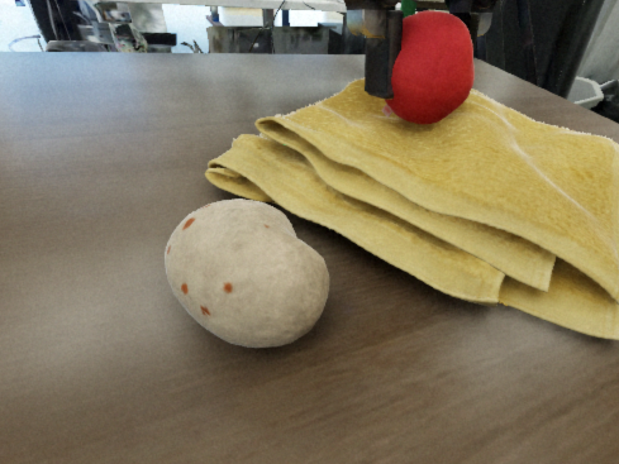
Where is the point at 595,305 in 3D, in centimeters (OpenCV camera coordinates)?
(11.1, 2.8, 11.9)

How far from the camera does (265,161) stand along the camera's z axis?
179 millimetres

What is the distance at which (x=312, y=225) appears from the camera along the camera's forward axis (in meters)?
0.160

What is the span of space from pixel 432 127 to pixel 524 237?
0.290 ft

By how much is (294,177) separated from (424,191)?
0.196ft

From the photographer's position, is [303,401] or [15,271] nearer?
[303,401]

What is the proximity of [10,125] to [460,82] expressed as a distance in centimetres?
24.1

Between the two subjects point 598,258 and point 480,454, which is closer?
point 480,454

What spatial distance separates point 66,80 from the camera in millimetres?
283

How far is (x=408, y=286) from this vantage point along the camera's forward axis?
13.2cm

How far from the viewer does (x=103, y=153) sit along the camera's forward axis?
204mm

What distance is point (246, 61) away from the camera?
35.0cm

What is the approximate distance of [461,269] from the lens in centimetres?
12.7

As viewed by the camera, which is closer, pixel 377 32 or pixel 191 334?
pixel 191 334

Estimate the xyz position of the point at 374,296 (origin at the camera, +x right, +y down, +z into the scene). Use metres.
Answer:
(0.025, 0.024, 0.128)

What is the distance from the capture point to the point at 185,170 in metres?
0.194

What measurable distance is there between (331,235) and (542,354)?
0.093 meters

